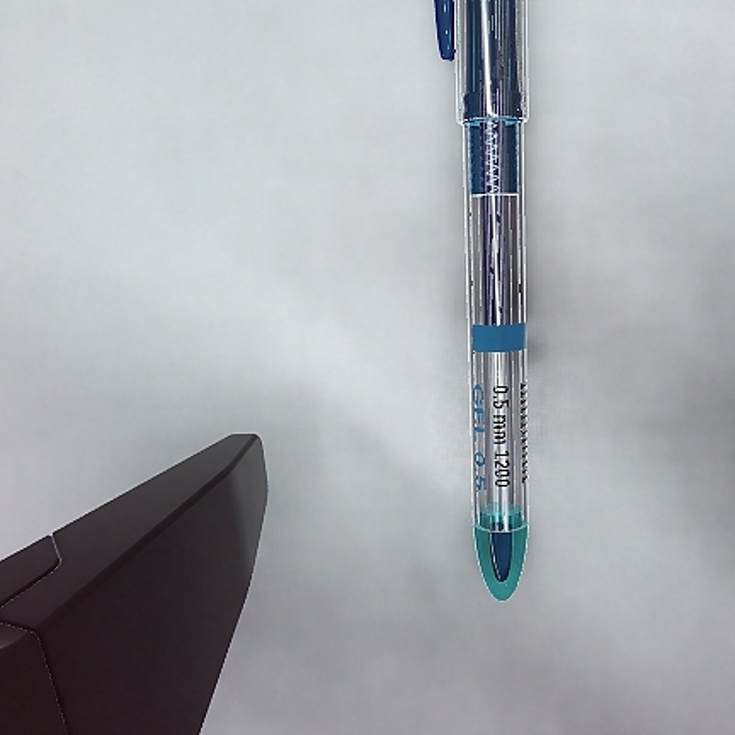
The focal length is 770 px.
(1) How long is the pen at (502, 225), as best you can tell in cm? Round it. Digits only.
Solution: 8
